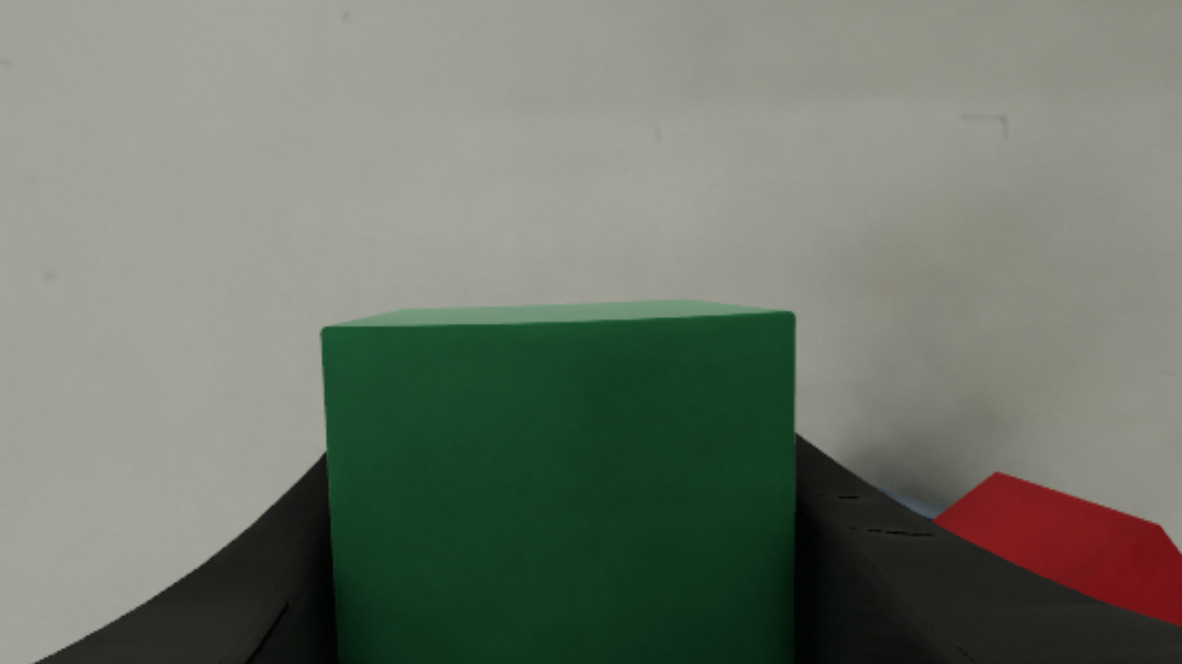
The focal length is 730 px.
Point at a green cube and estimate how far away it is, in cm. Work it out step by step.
Pixel: (497, 499)
Opposite edges: (333, 544), (793, 531)
Size in the image = √((793 − 333)² + (544 − 531)²) = 460 px
Actual size ≈ 4.9 cm
Depth = focal length × actual size ÷ size in the image = 730 × 4.9 ÷ 460 = 7.8 cm
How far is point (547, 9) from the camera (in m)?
0.239
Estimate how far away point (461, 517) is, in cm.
7.8
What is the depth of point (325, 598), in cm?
8.1
